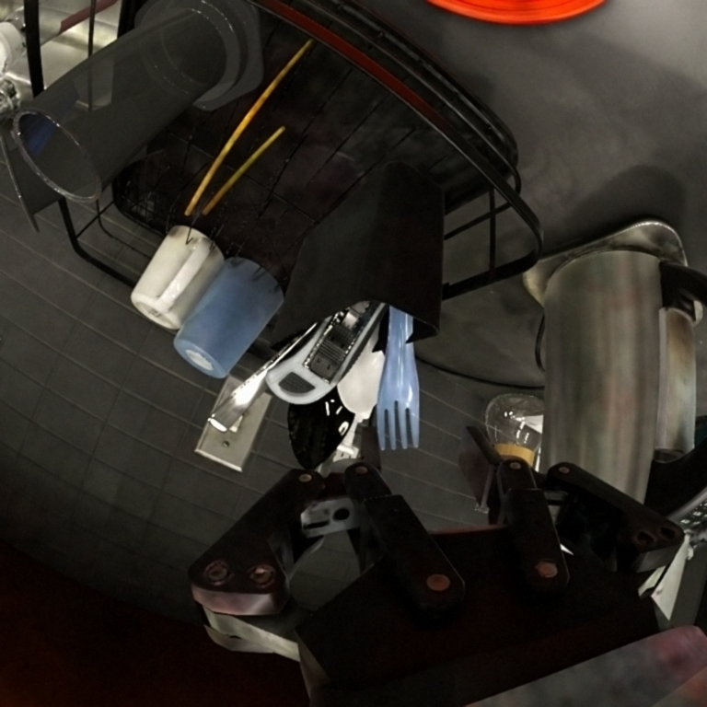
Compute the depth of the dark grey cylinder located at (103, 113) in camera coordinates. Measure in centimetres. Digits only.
9.9
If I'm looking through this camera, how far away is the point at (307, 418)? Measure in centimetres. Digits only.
29.4
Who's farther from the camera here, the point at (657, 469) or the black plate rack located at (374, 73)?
point at (657, 469)
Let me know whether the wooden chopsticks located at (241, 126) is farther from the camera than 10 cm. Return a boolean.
True
